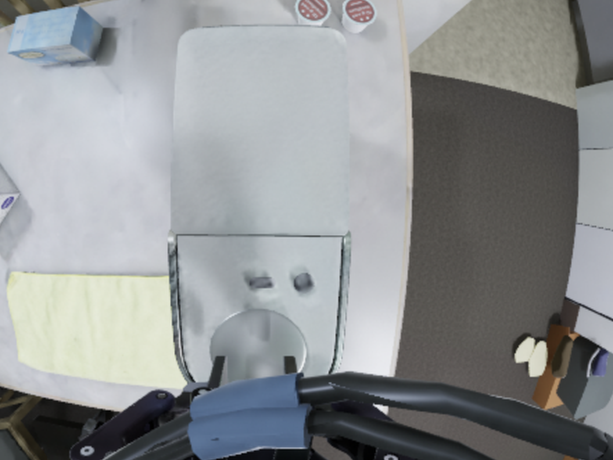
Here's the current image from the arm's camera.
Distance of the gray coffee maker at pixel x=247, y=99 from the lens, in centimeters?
20
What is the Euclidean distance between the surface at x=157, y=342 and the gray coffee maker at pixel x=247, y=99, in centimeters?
46
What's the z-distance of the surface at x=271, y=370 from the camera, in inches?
8
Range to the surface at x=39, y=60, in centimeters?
40
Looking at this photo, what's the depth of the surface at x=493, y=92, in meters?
1.29
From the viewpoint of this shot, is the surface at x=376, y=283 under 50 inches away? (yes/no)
yes
